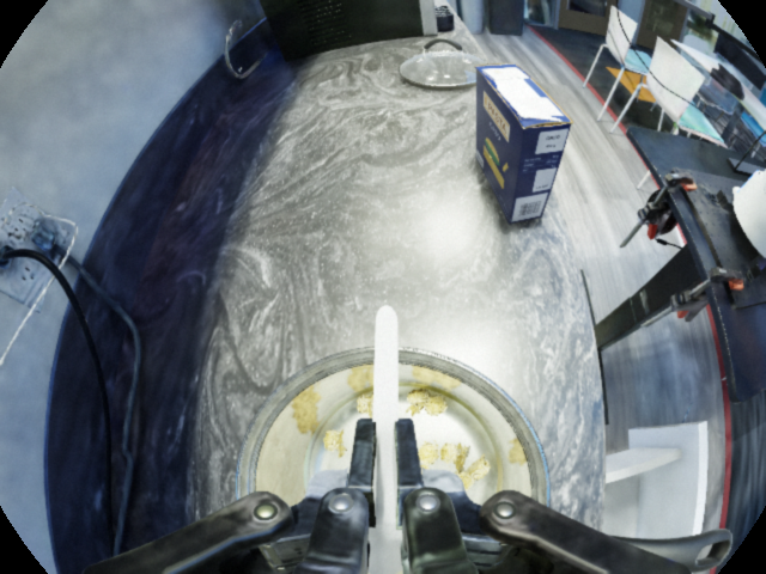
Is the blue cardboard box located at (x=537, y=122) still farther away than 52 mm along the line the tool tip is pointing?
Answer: yes
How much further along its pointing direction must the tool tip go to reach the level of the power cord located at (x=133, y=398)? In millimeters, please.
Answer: 154
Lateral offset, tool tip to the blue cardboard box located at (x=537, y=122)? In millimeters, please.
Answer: 114 right
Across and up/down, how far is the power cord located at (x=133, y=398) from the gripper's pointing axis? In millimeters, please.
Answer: 319 left, 114 down
